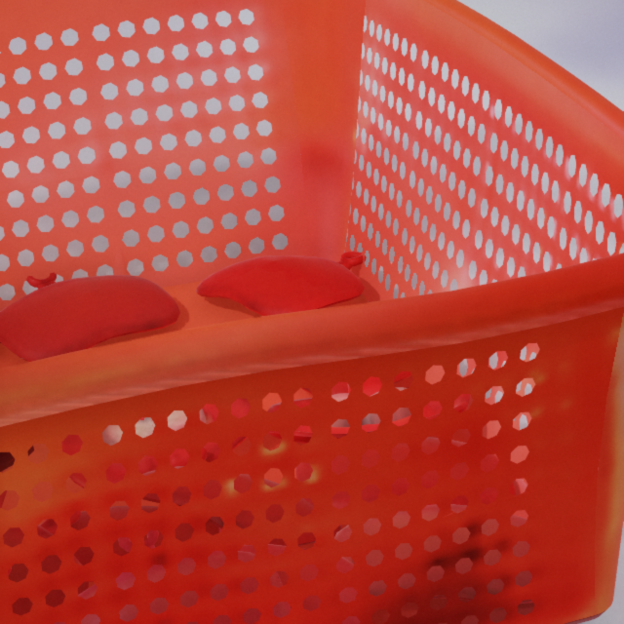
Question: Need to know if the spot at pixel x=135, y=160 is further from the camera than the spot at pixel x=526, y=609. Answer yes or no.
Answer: yes

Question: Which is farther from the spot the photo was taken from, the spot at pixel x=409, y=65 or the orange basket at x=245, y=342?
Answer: the spot at pixel x=409, y=65

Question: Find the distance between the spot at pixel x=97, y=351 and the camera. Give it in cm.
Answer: 47.9 cm

